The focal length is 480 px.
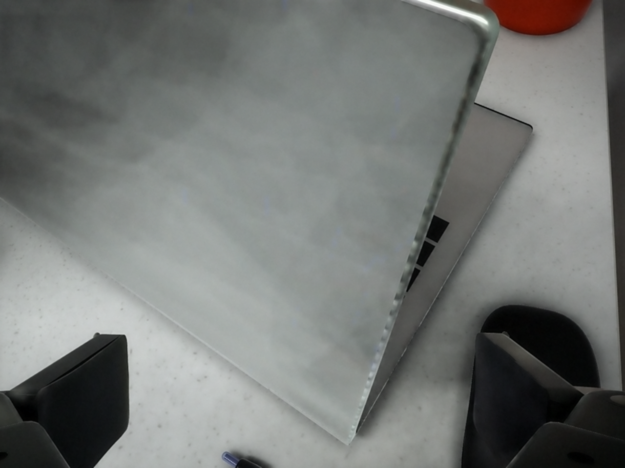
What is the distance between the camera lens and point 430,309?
0.951ft

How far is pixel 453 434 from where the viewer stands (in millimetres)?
259

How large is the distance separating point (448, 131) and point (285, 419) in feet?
0.74

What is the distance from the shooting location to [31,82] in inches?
7.02

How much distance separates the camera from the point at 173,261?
8.56 inches

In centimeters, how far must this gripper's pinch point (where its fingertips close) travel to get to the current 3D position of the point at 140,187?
9.7

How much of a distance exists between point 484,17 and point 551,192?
0.28 meters

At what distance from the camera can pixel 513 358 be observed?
0.318 feet

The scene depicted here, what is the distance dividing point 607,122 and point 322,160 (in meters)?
0.30

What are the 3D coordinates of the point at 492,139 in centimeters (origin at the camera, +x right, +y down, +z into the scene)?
(11.9, -6.2, 31.9)

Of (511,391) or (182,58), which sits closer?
(511,391)

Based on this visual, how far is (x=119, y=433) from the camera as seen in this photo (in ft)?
0.37

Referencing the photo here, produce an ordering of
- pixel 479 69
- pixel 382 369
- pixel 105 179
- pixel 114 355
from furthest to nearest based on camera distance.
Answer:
pixel 382 369 → pixel 105 179 → pixel 114 355 → pixel 479 69

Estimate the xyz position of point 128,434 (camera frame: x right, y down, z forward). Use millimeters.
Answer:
(-106, 115, 278)

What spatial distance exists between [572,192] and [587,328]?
89 mm

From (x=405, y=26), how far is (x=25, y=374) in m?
0.32

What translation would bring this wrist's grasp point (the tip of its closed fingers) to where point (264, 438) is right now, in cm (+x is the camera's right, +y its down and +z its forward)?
(-2.3, 7.9, 13.8)

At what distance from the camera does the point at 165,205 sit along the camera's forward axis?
0.18 metres

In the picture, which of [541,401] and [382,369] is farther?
[382,369]

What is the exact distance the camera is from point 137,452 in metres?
0.27

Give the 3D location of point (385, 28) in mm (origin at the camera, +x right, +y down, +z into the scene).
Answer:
(12, -34, 81)

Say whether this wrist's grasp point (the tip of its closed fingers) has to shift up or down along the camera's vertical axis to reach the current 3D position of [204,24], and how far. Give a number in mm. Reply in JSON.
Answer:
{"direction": "up", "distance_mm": 80}

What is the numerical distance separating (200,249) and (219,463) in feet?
0.47

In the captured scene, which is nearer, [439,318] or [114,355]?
[114,355]

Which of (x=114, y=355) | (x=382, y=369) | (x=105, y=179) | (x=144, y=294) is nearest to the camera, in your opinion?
(x=114, y=355)

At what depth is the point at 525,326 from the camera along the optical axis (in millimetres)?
255

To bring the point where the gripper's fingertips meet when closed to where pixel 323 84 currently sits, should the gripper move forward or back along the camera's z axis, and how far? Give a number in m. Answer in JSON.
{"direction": "back", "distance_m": 0.035}
